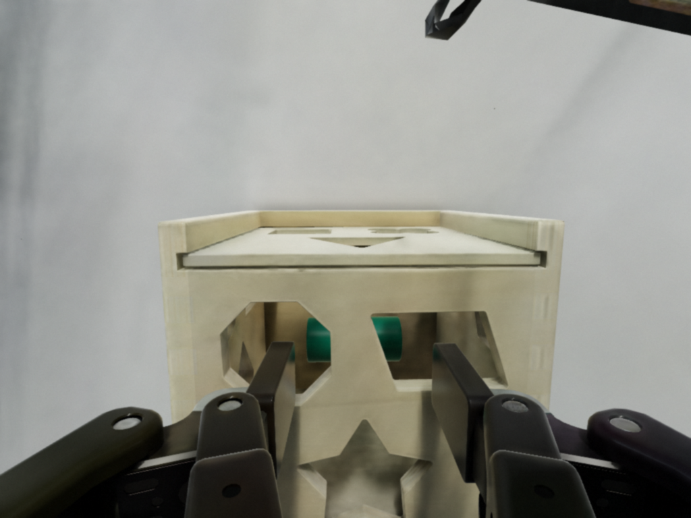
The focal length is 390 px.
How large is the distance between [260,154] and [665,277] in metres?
0.303

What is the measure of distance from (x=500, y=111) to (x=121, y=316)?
30.0 cm

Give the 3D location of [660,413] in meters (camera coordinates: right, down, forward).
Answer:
(0.242, 0.119, 0.302)

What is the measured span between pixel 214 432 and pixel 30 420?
315 millimetres

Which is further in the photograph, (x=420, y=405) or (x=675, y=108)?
(x=675, y=108)

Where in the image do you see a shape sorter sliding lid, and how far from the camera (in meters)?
[337,239], 0.196 meters

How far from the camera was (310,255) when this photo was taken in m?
0.137

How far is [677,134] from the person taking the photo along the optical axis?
0.271m

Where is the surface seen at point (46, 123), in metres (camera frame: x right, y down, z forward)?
(-0.197, -0.090, 0.259)

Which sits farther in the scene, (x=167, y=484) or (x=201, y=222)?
(x=201, y=222)

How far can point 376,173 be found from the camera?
10.61 inches

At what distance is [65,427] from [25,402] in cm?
3.4

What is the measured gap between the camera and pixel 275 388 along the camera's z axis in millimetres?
94

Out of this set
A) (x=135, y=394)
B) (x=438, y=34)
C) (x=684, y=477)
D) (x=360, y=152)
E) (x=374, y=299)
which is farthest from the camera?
(x=135, y=394)

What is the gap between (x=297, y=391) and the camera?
0.276 metres

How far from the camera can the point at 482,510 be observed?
0.083 m

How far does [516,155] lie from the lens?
0.270 metres

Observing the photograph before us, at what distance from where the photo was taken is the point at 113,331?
28.1 centimetres
